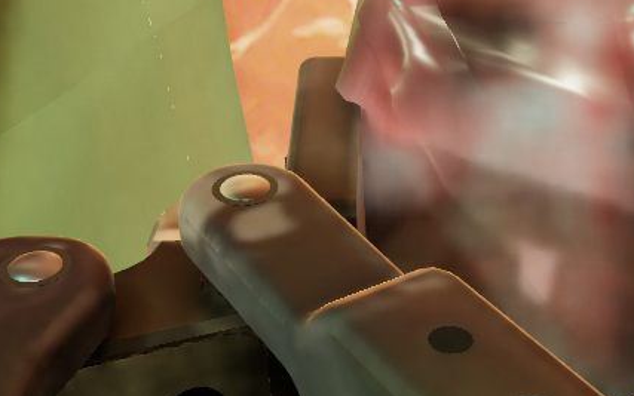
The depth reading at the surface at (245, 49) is 45.4 centimeters.
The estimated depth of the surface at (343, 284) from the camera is 10.8 centimeters.
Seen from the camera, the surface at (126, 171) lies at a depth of 41.6 centimeters.
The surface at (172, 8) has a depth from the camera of 42.8 centimeters.
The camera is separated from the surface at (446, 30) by 13.8 centimeters.
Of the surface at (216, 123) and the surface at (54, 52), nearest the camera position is the surface at (54, 52).
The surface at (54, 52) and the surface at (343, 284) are 29.5 centimeters apart.
